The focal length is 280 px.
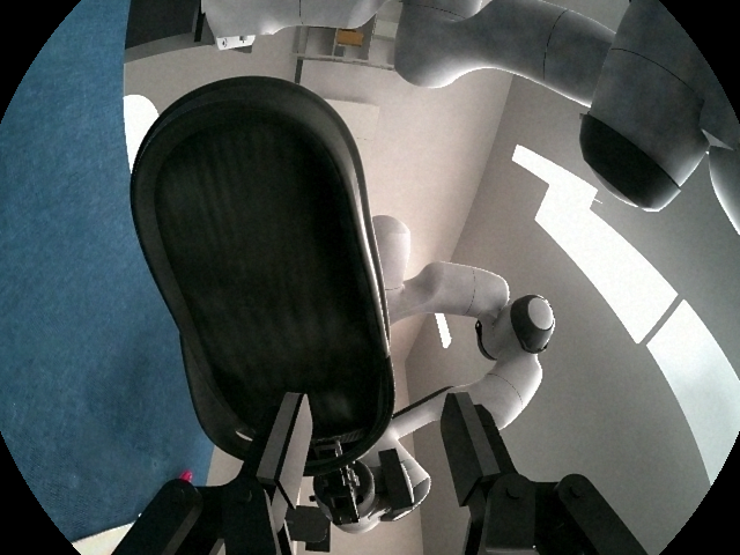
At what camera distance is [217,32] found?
0.809 ft

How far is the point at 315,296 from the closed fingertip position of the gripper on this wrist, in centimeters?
5.1

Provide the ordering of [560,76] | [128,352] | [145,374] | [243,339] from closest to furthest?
[243,339], [560,76], [128,352], [145,374]

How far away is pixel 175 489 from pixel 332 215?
94 millimetres

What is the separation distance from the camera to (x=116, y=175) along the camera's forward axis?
0.188 meters

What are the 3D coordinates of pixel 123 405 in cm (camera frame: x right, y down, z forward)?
(-30.4, 15.7, 21.7)

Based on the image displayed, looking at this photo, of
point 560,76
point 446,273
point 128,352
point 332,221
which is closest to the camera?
point 332,221

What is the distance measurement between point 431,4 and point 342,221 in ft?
1.238

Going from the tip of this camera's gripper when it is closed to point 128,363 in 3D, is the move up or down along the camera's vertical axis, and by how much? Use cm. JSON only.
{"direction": "down", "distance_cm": 5.7}

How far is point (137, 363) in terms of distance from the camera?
0.257 meters

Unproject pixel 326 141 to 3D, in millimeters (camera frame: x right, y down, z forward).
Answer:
(-11, -34, 63)

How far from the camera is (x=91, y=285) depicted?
0.580 feet

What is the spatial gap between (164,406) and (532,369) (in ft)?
2.153

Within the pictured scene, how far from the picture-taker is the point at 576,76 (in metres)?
0.164

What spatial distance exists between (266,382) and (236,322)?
4.6 cm

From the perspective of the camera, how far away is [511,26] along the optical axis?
176mm

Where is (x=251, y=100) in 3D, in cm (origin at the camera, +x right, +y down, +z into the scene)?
(-2.9, -4.3, 5.3)

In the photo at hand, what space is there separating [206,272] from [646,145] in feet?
0.847

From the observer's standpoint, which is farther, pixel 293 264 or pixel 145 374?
pixel 145 374

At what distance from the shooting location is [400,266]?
51.4cm

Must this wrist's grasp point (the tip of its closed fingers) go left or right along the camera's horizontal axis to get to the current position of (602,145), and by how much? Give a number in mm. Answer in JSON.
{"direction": "right", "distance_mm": 165}

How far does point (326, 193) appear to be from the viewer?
0.266 feet

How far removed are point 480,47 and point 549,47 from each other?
0.092 m

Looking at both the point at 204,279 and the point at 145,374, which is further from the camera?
the point at 145,374

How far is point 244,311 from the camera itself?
10.3cm

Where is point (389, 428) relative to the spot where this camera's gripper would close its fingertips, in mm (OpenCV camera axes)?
(31, 217, 350)

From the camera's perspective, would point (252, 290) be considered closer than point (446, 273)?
Yes
